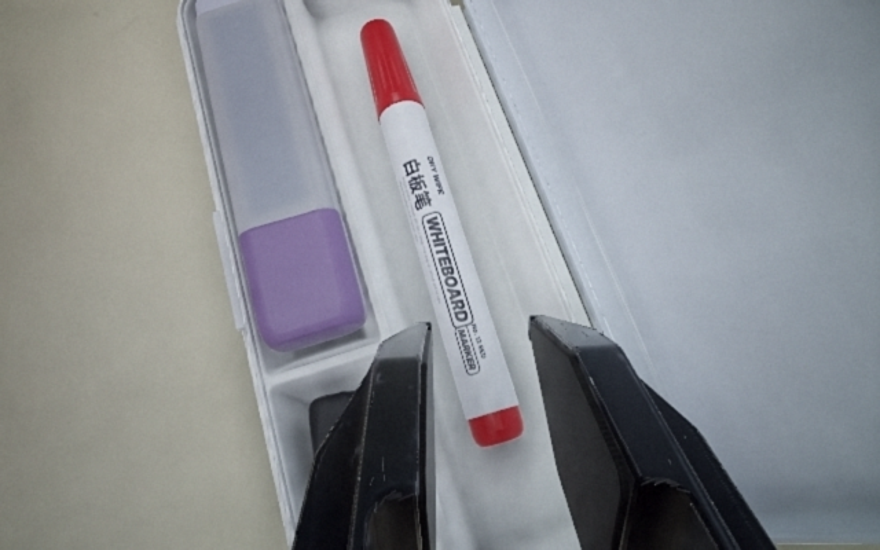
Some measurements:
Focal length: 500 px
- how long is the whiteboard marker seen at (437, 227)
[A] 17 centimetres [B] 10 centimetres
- B
